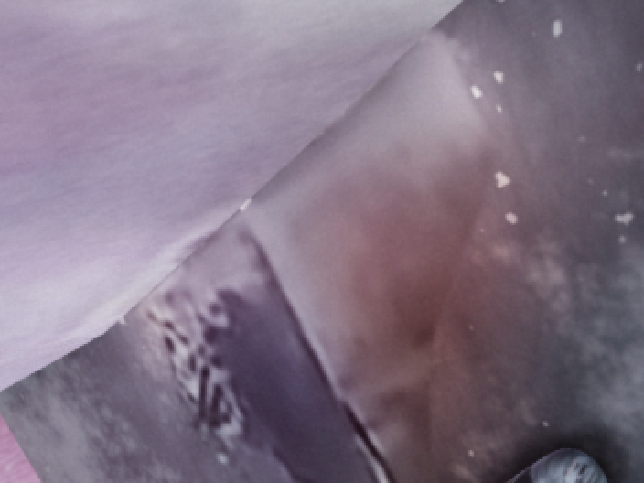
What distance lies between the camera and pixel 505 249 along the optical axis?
1.155ft

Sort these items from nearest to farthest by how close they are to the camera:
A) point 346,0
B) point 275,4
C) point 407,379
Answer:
1. point 275,4
2. point 346,0
3. point 407,379

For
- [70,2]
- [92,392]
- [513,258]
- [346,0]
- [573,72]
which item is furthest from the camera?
[92,392]

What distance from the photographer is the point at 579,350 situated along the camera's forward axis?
0.346m

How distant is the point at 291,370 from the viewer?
452mm

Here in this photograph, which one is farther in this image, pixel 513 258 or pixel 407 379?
pixel 407 379

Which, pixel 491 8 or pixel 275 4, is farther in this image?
pixel 491 8

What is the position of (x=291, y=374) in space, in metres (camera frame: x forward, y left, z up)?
(0.453, 0.014, -0.063)

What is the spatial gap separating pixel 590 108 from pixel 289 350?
19.5cm

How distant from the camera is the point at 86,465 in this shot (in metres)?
0.609

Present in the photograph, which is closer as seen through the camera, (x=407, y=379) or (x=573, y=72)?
(x=573, y=72)

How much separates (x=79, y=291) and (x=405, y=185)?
171mm

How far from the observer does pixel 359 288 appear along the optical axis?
406mm

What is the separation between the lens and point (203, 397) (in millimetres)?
504

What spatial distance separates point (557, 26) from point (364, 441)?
214 millimetres

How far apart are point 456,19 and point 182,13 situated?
125mm

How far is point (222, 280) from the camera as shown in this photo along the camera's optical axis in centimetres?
46.1

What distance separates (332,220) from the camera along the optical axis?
1.321 ft

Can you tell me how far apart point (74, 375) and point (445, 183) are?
31.0 centimetres

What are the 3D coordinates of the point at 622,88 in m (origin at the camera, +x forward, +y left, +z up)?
(0.303, -0.096, 0.049)

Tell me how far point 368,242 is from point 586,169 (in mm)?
105

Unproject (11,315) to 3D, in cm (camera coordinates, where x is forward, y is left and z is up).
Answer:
(43.9, 13.9, -3.4)

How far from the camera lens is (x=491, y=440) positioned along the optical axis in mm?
389
